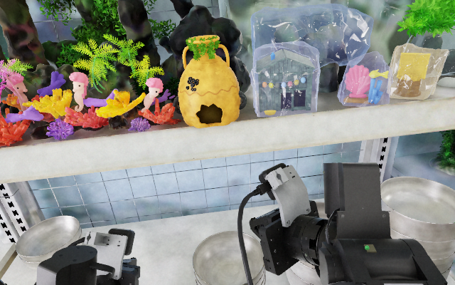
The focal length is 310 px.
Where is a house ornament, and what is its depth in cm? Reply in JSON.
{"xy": [298, 78], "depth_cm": 35.7}
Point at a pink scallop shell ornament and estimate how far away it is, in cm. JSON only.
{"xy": [372, 74], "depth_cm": 36.1}
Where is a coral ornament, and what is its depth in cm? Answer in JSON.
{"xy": [68, 115], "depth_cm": 35.8}
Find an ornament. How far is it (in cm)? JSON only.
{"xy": [18, 97], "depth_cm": 37.9}
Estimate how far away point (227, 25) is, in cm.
39.5
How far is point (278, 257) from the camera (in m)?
0.39
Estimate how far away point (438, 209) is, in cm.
54.6
